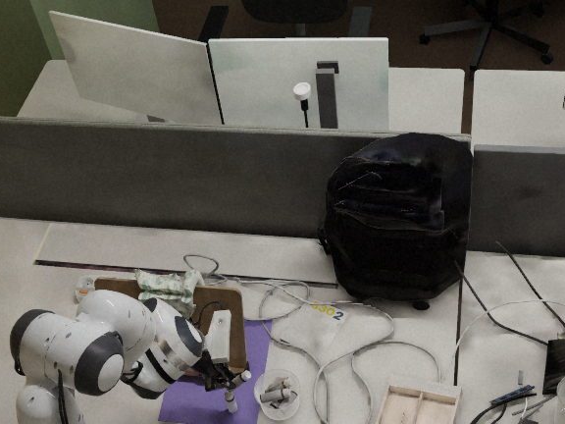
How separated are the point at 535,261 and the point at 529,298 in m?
0.132

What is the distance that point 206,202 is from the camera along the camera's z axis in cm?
257.4

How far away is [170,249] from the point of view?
2.609 m

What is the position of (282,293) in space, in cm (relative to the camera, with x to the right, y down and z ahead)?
(-0.1, 23.3, 245.3)

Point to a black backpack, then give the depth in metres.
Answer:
(371, 201), 2.153 metres

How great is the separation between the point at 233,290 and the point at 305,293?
0.346 metres

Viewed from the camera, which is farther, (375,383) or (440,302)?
(440,302)

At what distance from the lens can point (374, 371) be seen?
7.393 ft

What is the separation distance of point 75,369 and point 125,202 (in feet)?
4.063

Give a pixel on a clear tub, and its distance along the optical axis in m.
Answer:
(264,385), 2.218 m

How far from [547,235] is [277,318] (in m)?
0.780

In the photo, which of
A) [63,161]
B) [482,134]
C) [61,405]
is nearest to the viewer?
[61,405]

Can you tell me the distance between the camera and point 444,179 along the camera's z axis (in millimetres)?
2132

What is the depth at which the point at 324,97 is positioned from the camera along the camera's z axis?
251.6 centimetres

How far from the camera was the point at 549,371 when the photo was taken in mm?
2171

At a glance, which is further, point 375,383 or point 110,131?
point 110,131

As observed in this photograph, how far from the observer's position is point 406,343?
2.293 m

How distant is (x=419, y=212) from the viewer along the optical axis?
84.09 inches

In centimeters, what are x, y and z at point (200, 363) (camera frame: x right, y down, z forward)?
(-19.0, 35.2, 199.7)
